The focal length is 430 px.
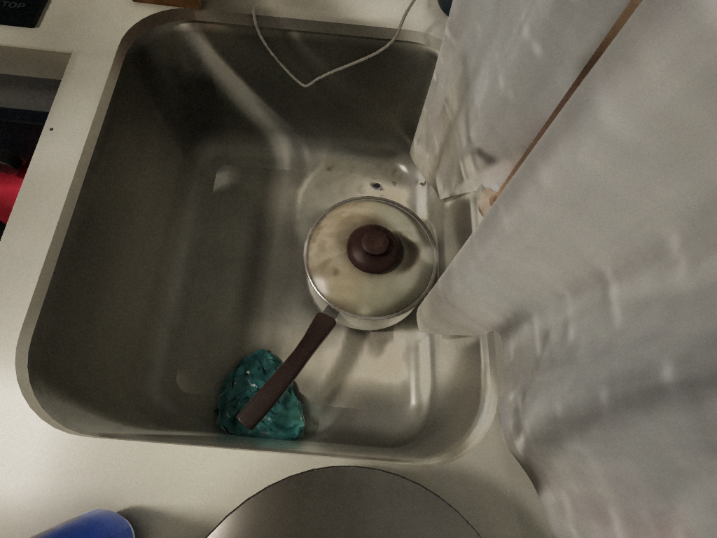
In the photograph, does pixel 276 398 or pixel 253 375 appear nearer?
pixel 276 398

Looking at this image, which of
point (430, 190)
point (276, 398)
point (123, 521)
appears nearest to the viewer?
point (123, 521)

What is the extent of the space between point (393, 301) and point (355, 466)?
0.31 m

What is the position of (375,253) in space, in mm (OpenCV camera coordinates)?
(23, -20, 563)

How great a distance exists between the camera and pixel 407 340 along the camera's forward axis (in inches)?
25.48

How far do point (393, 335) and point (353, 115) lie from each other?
354 mm

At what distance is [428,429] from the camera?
556 millimetres

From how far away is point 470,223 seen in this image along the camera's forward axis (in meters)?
0.49

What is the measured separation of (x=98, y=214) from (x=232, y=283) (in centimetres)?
22.4

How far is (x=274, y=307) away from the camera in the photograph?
2.136 feet

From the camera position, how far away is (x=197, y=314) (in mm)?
638

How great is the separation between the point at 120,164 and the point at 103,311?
0.17m

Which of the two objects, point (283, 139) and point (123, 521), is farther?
point (283, 139)

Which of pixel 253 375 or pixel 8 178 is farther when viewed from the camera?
pixel 8 178

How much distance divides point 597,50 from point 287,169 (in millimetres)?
545

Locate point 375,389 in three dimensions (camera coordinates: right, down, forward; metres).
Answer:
(0.025, 0.175, 0.618)

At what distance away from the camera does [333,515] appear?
261mm

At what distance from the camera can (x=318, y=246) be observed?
1.962 ft

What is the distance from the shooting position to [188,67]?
0.60 meters

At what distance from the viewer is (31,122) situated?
0.60 metres

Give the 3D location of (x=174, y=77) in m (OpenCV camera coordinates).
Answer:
(-0.260, -0.271, 0.604)

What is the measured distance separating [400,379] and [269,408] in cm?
20.6

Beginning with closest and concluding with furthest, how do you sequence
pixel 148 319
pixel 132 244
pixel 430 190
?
pixel 132 244
pixel 148 319
pixel 430 190
